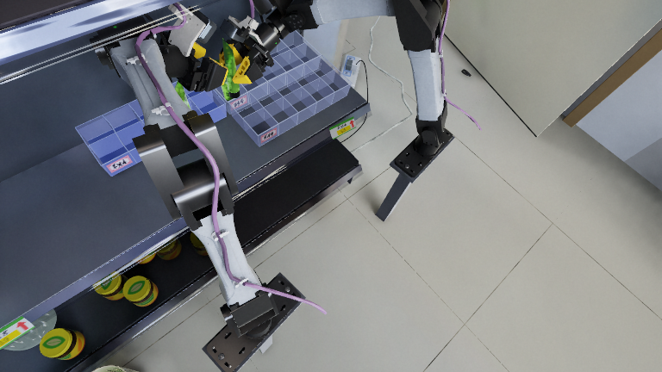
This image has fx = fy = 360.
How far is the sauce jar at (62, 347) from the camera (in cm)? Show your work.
Actual size ≈ 7.5 cm
Edges: (62, 328), (62, 359)
Size in the image = 359 - 328 = 31 px
Depth = focal length · actual size / size in the image = 360 · 7.5 / 31 = 87.1 cm
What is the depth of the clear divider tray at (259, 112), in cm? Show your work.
Actual size ≈ 14.1 cm
Edges: (278, 76), (304, 120)
Size in the image = √((304 - 278)² + (120 - 76)²) = 51 px
Depth = focal length · actual size / size in the image = 360 · 14.1 / 51 = 99.5 cm
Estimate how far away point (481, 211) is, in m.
1.47
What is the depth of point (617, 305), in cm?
135.4
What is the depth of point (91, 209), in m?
0.81
